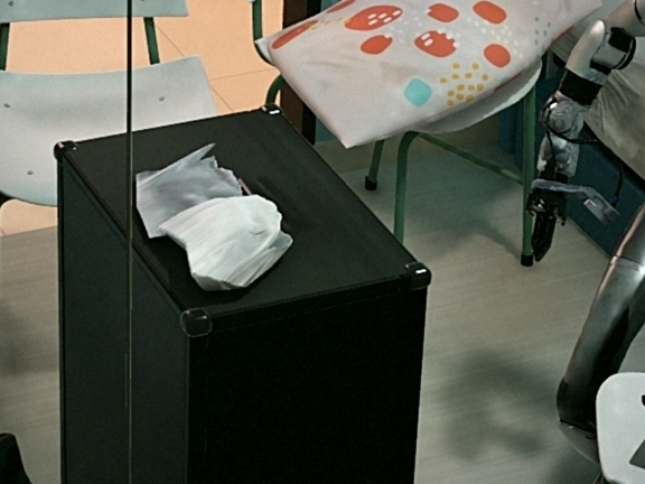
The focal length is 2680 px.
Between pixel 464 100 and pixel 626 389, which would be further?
pixel 464 100

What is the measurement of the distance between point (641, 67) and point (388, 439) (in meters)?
1.590

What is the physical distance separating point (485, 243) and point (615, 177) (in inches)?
11.45

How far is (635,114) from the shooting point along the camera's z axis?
490.1 cm

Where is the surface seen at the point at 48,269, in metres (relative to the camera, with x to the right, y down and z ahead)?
(-0.508, 0.051, 4.971)

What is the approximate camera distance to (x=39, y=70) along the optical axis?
5.658 meters

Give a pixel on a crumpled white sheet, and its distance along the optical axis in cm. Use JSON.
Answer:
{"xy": [233, 230], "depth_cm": 333.1}

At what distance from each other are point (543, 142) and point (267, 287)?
101.9 cm

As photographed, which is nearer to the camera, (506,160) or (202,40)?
(506,160)

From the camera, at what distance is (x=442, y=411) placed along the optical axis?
4.622 metres

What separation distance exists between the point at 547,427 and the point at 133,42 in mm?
1618

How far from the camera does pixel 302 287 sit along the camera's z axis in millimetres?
3331

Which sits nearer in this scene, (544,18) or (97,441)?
(97,441)

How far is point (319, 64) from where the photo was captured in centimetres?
460.7

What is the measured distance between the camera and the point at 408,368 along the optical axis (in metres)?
3.439

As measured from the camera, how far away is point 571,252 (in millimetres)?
5099

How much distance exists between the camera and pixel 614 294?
413.1 cm

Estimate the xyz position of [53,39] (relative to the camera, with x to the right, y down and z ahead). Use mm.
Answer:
(-581, -436, 5782)
